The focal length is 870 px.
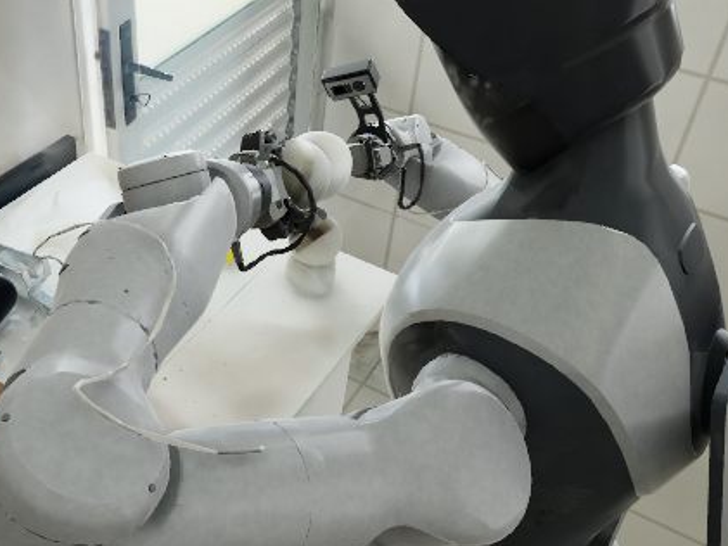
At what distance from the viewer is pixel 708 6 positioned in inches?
74.39

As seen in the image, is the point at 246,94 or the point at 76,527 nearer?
the point at 76,527

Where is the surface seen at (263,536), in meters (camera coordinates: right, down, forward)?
(-0.059, 0.152, 0.507)

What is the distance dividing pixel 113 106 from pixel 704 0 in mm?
1242

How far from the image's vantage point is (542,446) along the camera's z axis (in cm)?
71.4

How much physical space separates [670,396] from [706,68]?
144.7 centimetres

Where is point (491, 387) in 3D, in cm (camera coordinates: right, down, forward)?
(9.6, 8.7, 68.1)

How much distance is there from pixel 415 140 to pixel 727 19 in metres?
1.011

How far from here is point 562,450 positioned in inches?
28.32

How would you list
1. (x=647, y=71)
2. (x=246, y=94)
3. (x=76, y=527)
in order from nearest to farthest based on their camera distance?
1. (x=76, y=527)
2. (x=647, y=71)
3. (x=246, y=94)

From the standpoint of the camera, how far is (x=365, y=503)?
1.838 feet

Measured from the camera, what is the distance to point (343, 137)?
248.6cm

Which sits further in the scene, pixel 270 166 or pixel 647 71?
pixel 270 166

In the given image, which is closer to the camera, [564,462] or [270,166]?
[564,462]

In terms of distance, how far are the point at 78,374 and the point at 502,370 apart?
0.337 meters

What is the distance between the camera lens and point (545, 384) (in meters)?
0.677

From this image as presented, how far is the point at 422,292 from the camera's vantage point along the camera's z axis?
745 mm

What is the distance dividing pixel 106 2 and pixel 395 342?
3.025 feet

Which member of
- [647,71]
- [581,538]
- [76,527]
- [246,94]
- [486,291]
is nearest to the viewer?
[76,527]

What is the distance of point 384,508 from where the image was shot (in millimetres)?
572

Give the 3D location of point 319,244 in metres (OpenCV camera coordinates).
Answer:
(-0.065, -0.041, 1.239)

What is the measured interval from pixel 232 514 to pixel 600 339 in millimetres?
320

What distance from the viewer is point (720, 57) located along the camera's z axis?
76.28 inches
